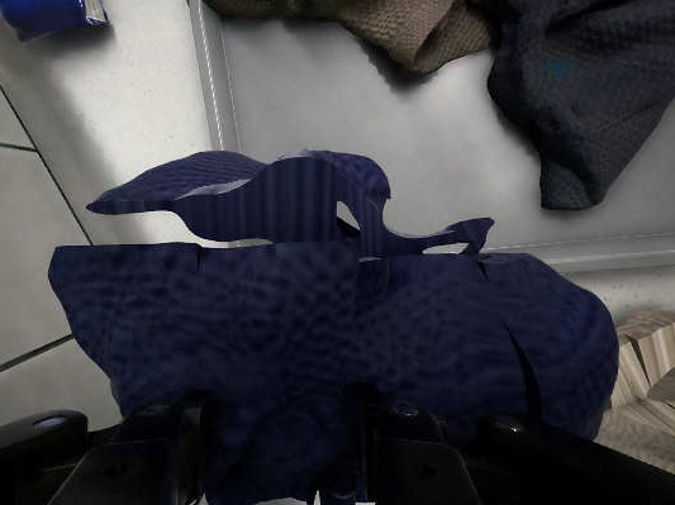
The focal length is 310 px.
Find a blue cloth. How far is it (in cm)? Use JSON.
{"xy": [275, 336], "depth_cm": 8.5}
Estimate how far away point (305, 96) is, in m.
0.271
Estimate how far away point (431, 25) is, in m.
0.214
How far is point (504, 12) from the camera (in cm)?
21.5
